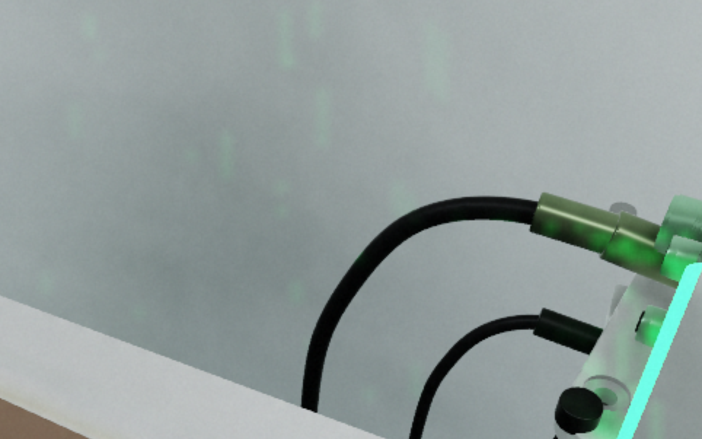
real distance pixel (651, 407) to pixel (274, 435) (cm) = 13.6
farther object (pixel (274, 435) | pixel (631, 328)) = pixel (631, 328)
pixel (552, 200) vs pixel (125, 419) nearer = pixel (125, 419)
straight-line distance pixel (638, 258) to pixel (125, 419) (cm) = 21.1
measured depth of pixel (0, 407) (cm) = 15.6
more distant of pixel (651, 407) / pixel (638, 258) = pixel (638, 258)
